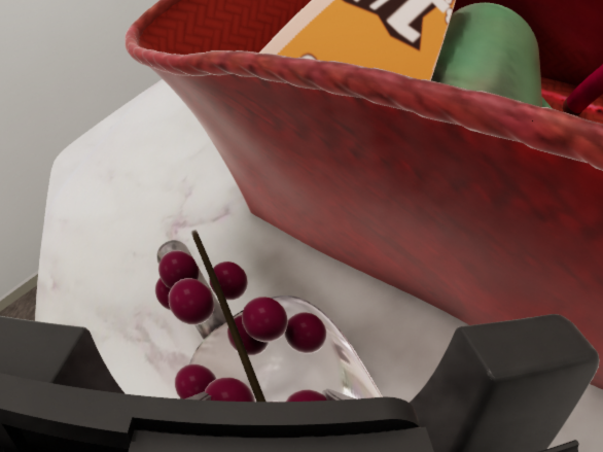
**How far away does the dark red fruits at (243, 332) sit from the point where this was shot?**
Roughly 17.1 cm.

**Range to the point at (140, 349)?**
The camera is 29.1 cm from the point at (140, 349).

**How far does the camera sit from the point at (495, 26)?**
22.3 cm or so.

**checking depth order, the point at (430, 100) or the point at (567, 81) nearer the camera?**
The point at (430, 100) is closer.

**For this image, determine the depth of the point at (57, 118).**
Around 122.1 cm.

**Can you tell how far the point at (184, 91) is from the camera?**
About 19.6 cm.

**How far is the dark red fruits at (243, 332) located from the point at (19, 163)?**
About 149.2 cm, straight-line.

